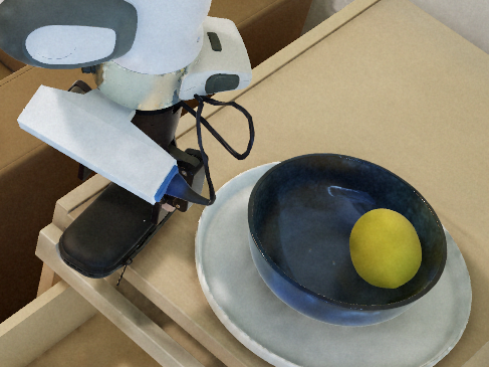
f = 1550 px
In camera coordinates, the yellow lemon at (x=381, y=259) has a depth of 5 feet.
